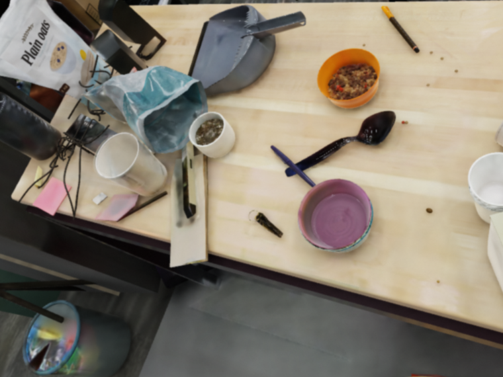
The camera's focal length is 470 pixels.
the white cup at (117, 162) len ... 14 centimetres
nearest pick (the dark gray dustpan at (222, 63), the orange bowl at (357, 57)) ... The orange bowl
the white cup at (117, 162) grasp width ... 9 centimetres
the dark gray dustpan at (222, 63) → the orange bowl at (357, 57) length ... 32 centimetres
